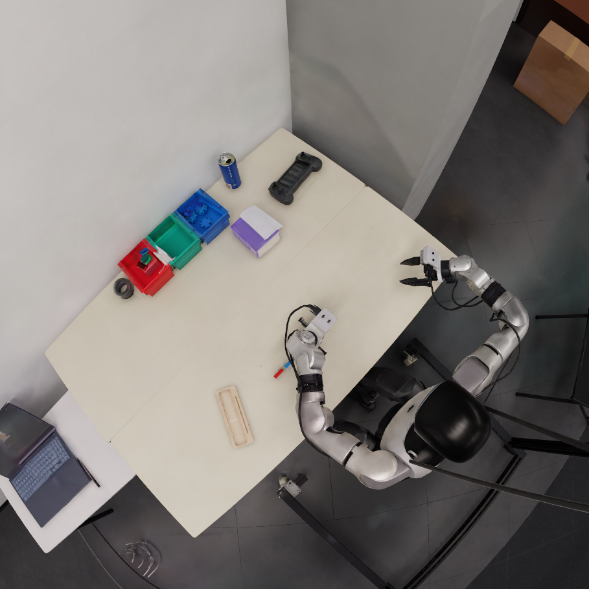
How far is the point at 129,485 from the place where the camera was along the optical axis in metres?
1.664

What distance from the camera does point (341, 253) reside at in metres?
1.181

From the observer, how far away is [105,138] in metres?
0.769

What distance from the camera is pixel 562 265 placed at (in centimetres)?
197.4

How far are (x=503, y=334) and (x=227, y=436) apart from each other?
2.577 ft

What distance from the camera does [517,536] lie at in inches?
60.49

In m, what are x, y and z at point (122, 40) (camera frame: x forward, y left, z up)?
(0.609, 0.344, 0.540)

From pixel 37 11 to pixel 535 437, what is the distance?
253.4 centimetres

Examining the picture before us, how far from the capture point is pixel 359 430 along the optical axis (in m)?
1.122

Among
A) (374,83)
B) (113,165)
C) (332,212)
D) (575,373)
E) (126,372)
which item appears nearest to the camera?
(113,165)

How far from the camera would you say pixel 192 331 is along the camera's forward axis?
1.117 m

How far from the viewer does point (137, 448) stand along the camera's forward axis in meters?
1.011

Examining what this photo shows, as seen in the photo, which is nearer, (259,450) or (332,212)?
(259,450)

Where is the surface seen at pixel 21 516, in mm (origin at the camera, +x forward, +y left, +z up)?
(1055, 1074, -917)

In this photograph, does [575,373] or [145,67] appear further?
[575,373]

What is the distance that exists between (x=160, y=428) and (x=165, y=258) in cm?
52.3

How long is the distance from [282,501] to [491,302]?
4.503 feet
